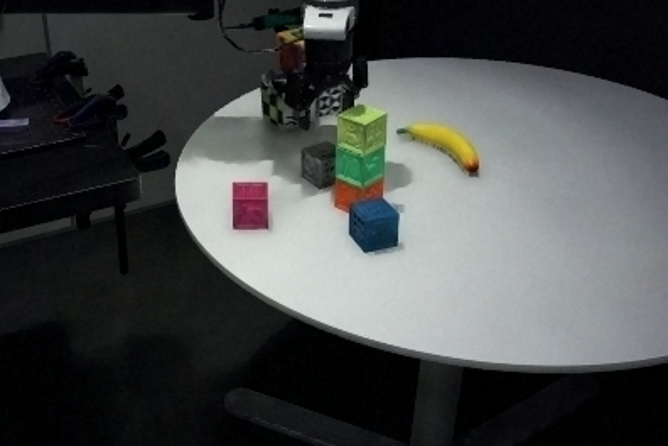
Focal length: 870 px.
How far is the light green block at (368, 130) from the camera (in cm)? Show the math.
Physical span ≈ 7.2 cm
Edges: (337, 129), (386, 132)
Span in pixels = √((386 − 337)² + (132 − 129)²) = 49 px
Distance = focal length × physical span ÷ span in pixels = 870 × 7.2 ÷ 49 = 127.8 cm
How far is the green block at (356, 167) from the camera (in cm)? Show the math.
Physical span ≈ 7.3 cm
Edges: (336, 167), (384, 167)
Span in pixels = 384 − 336 = 48 px
Distance = focal length × physical span ÷ span in pixels = 870 × 7.3 ÷ 48 = 132.3 cm
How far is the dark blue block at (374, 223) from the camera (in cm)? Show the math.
Physical span ≈ 7.7 cm
Edges: (374, 197), (374, 250)
Span in pixels = 250 − 197 = 53 px
Distance = focal length × physical span ÷ span in pixels = 870 × 7.7 ÷ 53 = 126.4 cm
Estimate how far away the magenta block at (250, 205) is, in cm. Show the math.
Physical span ≈ 7.2 cm
Edges: (250, 182), (250, 229)
Span in pixels = 229 − 182 = 47 px
Distance = focal length × physical span ÷ span in pixels = 870 × 7.2 ÷ 47 = 133.3 cm
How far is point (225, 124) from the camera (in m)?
1.649
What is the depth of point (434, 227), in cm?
130.3
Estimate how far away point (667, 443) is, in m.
1.863
